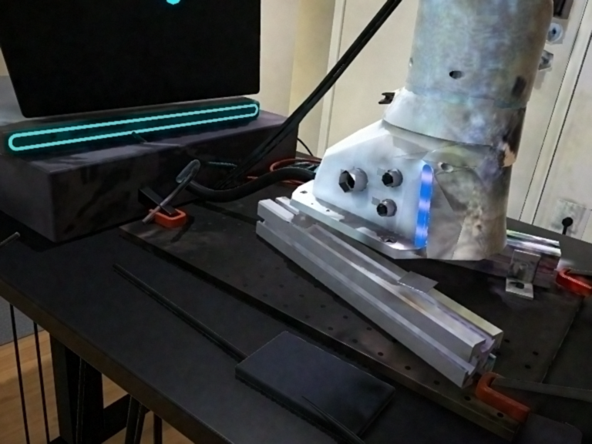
The distance between the camera and the point at (x=184, y=236) comes out to 61 cm.
Measured point to point, the point at (x=184, y=236) and the point at (x=310, y=239) are 16 cm apart.
The straight-line distance between the point at (x=29, y=151) and the point at (x=472, y=361) is 51 cm.
The distance separating the point at (x=416, y=125) and the point at (x=42, y=14) is roughly 41 cm.
Comparing the point at (x=472, y=361) with the point at (x=281, y=250), the object at greater depth is the point at (x=281, y=250).
Weighing the point at (x=416, y=125) against the point at (x=42, y=14) for camera distance, the nearer is the point at (x=416, y=125).
The distance from the camera to the point at (x=310, y=239) is 55 cm.
